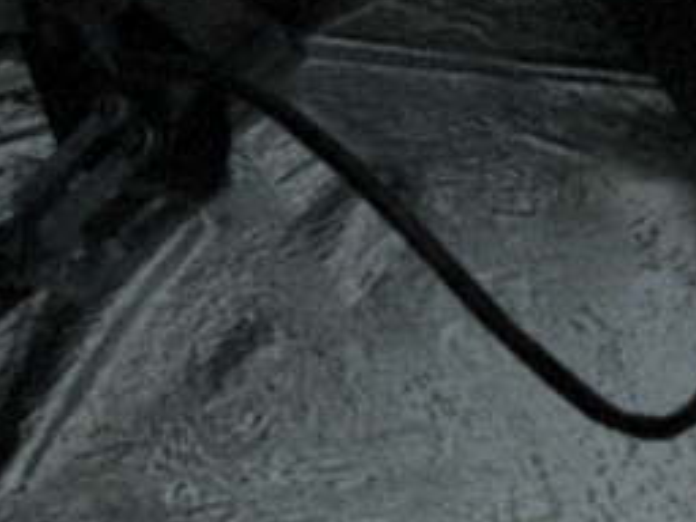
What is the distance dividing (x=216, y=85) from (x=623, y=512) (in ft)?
1.30

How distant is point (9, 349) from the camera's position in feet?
4.06

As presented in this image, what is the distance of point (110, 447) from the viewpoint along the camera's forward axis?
1.20 m

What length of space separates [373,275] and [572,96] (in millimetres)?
142

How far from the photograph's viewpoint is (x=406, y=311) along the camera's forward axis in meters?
1.27

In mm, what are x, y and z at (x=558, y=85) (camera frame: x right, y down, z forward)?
(81, -67, 1392)

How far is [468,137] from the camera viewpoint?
1.36m

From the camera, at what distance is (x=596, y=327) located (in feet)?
4.19

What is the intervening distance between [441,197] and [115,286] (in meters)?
0.13

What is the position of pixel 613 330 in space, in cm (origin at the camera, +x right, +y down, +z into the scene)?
(9.3, 2.4, 127.7)

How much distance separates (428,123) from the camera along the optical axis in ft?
4.47

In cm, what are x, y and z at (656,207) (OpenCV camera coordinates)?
(11.4, -2.0, 133.6)

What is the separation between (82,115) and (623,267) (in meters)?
0.41

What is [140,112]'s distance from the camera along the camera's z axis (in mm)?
925

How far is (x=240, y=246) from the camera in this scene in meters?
1.29

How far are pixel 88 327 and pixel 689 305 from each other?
215mm

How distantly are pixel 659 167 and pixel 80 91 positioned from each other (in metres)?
0.46

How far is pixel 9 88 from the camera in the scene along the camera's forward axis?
135.6cm
